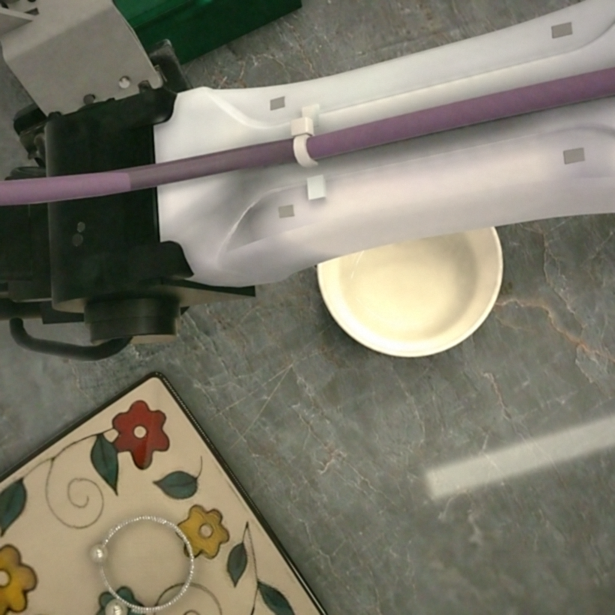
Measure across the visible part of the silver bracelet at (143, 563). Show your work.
True span ≈ 6.4 cm
Endpoints: (132, 517), (156, 611)
Span in the image = √((156 - 132)² + (611 - 517)²) = 97 px
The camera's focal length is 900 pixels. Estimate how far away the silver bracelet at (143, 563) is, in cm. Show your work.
Depth = focal length · true span / span in the image = 900 · 6.4 / 97 = 59.4 cm
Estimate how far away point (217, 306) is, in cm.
64.4
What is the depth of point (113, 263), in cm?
30.0
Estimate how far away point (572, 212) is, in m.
0.267
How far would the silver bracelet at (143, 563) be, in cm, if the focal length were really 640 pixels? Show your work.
Depth = focal length · true span / span in the image = 640 · 6.4 / 97 = 42.2 cm
